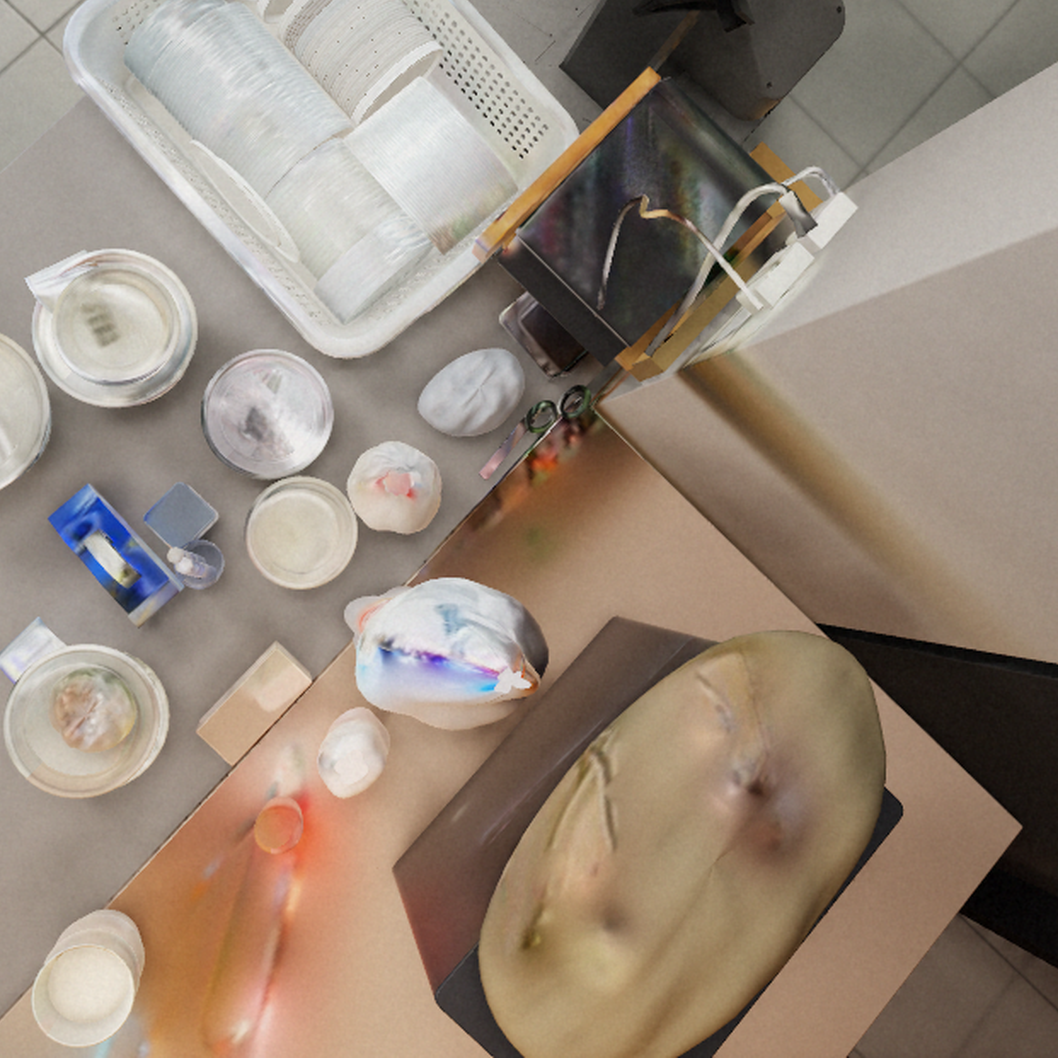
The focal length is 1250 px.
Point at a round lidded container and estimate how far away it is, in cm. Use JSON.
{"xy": [261, 396], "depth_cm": 125.3}
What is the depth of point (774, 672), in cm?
96.8
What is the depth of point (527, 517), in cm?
133.9
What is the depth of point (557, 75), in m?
2.052
